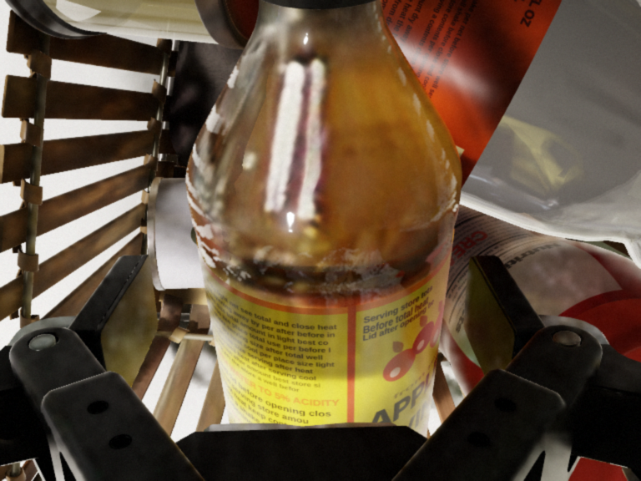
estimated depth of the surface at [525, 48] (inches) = 7
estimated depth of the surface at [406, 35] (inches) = 7
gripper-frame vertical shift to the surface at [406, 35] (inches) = up by 2
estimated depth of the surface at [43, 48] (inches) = 6
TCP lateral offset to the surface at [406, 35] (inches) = right by 1
